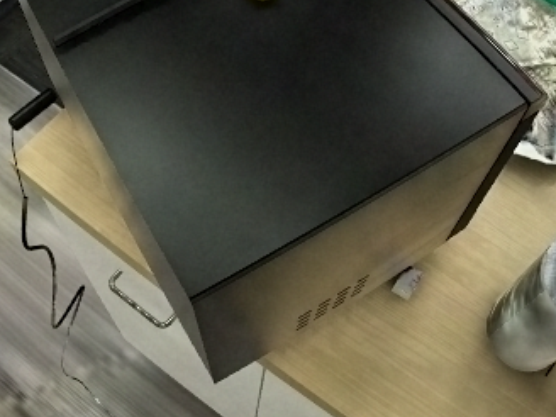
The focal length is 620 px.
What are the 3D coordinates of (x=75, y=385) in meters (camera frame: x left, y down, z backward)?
(0.499, 0.446, -1.438)

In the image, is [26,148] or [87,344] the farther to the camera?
[87,344]

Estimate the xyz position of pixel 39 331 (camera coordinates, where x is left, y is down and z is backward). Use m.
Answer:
(0.613, 0.323, -1.495)

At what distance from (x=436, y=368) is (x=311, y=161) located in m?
0.337

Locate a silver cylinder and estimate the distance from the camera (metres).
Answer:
(555,307), 0.522 metres

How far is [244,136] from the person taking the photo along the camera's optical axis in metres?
0.433

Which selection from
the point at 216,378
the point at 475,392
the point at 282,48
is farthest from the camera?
the point at 475,392

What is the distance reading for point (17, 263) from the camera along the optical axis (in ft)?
5.173

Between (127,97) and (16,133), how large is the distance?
1502 millimetres

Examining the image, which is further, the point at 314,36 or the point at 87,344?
the point at 87,344

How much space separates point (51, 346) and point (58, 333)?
40 mm

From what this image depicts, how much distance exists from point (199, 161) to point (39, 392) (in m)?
1.238

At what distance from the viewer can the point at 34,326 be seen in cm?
150.0

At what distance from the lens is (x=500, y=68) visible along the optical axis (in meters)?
0.467

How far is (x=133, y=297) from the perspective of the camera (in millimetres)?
914

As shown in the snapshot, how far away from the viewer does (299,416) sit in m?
0.802

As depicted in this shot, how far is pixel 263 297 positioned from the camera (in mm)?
451

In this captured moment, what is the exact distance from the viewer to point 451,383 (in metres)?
0.637
